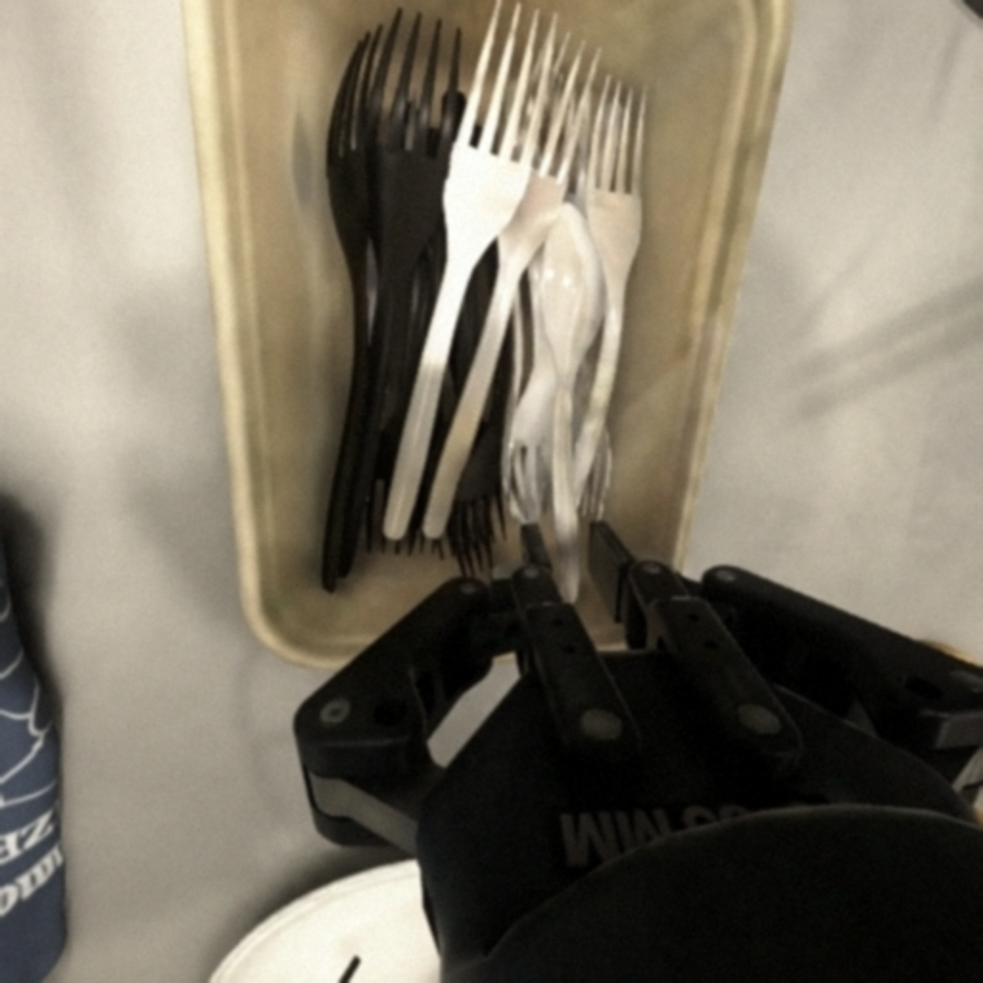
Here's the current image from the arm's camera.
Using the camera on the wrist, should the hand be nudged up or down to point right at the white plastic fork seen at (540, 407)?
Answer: Up.
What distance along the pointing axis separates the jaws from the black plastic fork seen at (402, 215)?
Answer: 0.008 m.
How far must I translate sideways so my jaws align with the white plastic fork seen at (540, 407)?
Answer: Left: 0.008 m.
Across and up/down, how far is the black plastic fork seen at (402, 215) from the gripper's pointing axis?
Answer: Left: 0.056 m, then up: 0.114 m.
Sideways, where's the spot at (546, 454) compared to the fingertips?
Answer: Left: 0.005 m.
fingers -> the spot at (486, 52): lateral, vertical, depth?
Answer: Left: 0.029 m, then up: 0.155 m, then forward: 0.005 m.
